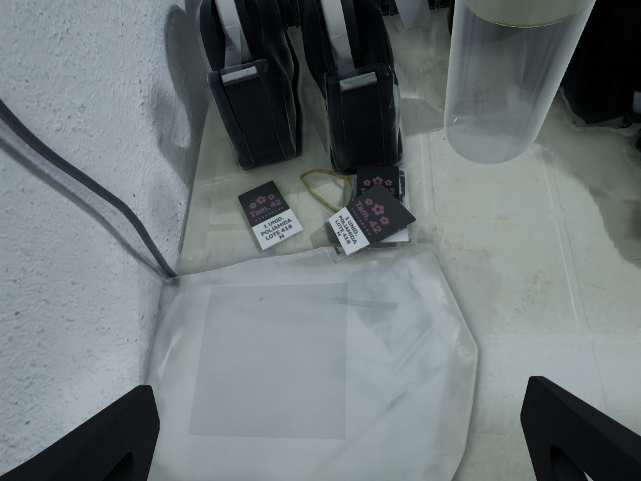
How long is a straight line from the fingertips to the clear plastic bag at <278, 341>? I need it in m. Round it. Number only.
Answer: 0.26
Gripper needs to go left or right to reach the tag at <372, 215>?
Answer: right
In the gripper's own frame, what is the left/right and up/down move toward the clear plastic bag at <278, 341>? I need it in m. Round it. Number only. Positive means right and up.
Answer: -0.04, -0.15
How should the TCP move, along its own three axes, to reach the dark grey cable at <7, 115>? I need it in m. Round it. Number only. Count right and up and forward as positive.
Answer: -0.17, 0.04, 0.15
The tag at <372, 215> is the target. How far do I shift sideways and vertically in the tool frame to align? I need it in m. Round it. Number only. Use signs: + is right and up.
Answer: 0.03, -0.07
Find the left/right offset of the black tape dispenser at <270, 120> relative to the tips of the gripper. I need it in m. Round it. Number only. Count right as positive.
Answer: -0.06
